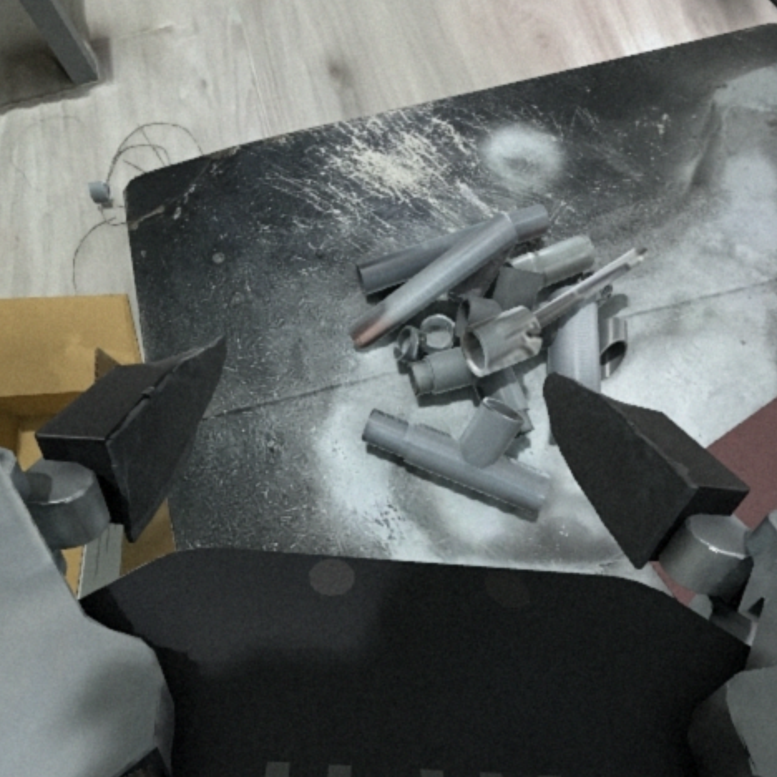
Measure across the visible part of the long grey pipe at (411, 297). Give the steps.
True size ≈ 12.3 cm
Endpoints: (353, 342), (512, 223)
Size in the image = √((512 - 353)² + (342 - 223)²) = 199 px
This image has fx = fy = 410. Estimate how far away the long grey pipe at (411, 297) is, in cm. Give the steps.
Distance = focal length · true size / size in the image = 410 · 12.3 / 199 = 25.3 cm
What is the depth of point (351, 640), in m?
0.04
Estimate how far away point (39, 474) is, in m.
0.06
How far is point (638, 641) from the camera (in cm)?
4.2
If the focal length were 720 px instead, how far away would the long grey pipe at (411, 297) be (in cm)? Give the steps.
Distance = focal length · true size / size in the image = 720 · 12.3 / 199 = 44.5 cm
